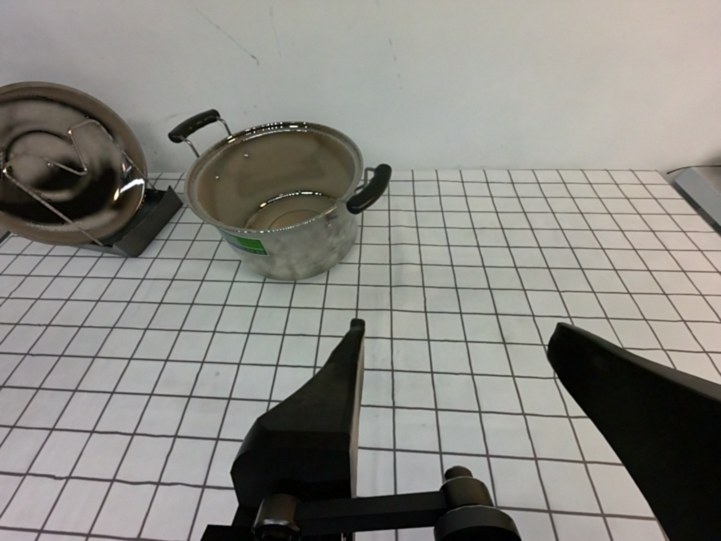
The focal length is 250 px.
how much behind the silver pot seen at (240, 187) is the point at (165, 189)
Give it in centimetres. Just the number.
9.1

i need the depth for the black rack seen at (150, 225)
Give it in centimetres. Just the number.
42.5

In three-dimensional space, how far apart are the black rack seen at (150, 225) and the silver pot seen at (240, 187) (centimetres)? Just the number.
16.5

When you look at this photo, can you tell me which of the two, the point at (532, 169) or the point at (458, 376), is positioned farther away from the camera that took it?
point at (532, 169)

